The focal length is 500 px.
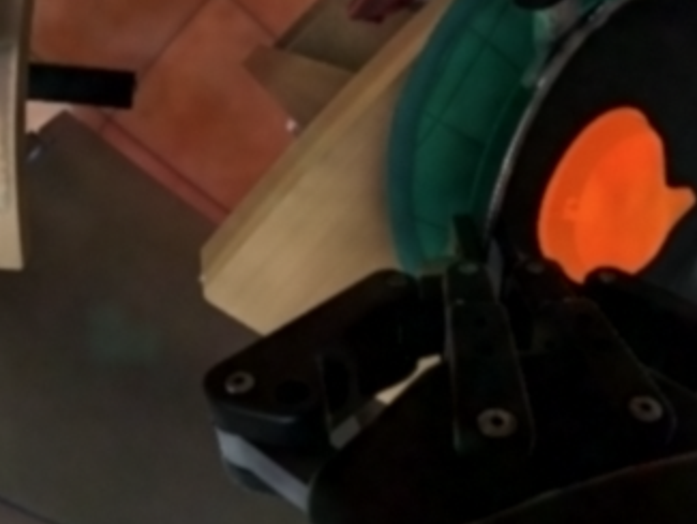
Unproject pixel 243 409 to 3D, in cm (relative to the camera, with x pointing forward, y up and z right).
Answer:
(8.3, -2.5, -1.8)

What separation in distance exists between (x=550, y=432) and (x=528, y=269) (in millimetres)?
53

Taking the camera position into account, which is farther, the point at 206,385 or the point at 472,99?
the point at 472,99

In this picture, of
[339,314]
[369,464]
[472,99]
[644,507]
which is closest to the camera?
[644,507]

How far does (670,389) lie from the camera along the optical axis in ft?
0.27

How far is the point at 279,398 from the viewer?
3.42 inches

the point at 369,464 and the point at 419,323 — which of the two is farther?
the point at 419,323

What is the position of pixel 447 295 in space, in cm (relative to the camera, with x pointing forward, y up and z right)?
(11.4, -0.8, 2.2)

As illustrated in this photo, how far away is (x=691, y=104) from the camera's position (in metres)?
0.20

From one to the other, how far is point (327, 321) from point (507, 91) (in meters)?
0.12

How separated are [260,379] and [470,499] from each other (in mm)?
42

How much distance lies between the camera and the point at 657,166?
0.612 ft

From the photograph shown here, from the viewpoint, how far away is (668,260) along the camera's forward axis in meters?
0.23

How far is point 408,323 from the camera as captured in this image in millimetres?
117

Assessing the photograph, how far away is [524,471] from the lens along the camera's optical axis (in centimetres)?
7.0

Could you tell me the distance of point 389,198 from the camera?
18.5cm
